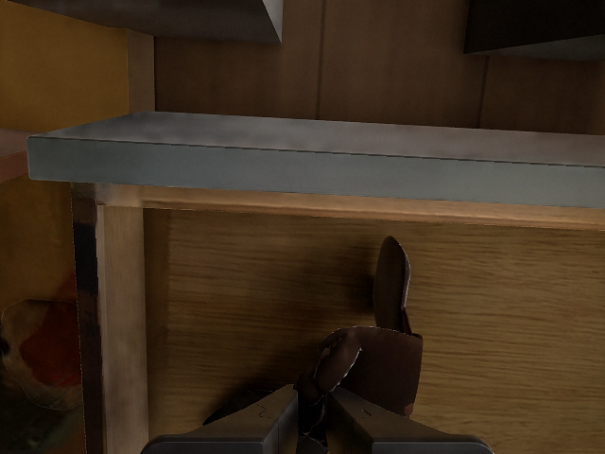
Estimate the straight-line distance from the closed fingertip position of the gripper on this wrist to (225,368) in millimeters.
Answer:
112

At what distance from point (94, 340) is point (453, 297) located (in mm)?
178

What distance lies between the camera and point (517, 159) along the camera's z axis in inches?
7.12

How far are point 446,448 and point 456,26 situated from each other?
0.49 meters

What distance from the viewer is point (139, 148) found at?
17.1cm

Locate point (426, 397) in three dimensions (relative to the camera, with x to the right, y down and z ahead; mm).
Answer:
(69, 95, 304)

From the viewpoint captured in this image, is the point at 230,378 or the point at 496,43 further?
the point at 496,43

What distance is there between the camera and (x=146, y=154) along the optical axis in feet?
0.56

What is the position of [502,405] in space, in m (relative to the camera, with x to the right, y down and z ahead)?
(0.112, 0.100, 0.306)

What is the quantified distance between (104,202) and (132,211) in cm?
5.1

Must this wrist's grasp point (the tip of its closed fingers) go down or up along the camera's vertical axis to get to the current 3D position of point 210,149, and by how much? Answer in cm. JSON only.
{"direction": "up", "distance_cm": 8.5}

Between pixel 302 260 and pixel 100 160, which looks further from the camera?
pixel 302 260

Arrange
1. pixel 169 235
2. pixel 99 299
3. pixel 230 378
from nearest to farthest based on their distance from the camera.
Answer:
pixel 99 299
pixel 169 235
pixel 230 378

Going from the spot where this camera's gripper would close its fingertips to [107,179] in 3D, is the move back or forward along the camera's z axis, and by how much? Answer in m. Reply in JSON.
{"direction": "back", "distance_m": 0.023}

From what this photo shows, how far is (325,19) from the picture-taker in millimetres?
531

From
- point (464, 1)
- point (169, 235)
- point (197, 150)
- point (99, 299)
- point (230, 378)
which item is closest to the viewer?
point (197, 150)

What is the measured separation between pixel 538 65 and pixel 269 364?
0.42 m

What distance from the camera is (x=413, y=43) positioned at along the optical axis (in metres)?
0.54

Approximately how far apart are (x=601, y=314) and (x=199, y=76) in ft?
1.36

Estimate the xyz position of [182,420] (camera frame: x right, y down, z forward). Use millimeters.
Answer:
(-67, 109, 306)

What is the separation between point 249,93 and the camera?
0.55 m

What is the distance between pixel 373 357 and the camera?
191 millimetres

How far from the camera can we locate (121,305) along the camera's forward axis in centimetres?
24.6

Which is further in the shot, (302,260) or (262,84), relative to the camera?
(262,84)

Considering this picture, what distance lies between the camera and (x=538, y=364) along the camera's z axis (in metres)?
0.30

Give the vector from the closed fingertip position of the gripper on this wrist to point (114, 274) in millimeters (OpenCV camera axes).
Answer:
(-85, -40, 38)

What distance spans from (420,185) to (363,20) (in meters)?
0.40
